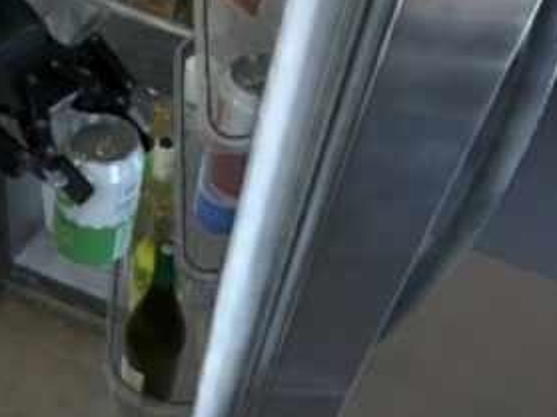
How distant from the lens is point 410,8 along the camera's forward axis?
523 mm

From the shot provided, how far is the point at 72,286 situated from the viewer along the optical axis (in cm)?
175.4

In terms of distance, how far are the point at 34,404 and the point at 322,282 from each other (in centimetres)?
116.8

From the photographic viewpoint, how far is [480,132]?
5.086 ft

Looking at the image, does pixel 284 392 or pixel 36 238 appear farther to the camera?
pixel 36 238

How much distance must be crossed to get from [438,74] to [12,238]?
1.341 metres

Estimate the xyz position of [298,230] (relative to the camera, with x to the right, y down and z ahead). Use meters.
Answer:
(0.016, 0.018, 0.679)

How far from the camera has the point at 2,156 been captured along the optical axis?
1.849ft

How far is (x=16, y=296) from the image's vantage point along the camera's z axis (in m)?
1.815

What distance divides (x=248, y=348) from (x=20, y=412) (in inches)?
40.48

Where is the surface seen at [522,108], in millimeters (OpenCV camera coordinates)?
(180, -74, 618)

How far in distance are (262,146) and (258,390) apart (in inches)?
12.68

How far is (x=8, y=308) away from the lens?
1.840 meters

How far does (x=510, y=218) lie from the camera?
1.407 m

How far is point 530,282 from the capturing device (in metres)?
1.358

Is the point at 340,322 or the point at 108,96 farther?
the point at 340,322

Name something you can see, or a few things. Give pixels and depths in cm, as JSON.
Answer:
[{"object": "drink can", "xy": [232, 98], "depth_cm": 64.4}, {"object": "soda can", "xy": [100, 228], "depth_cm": 62.7}]

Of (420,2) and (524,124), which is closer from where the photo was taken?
(420,2)
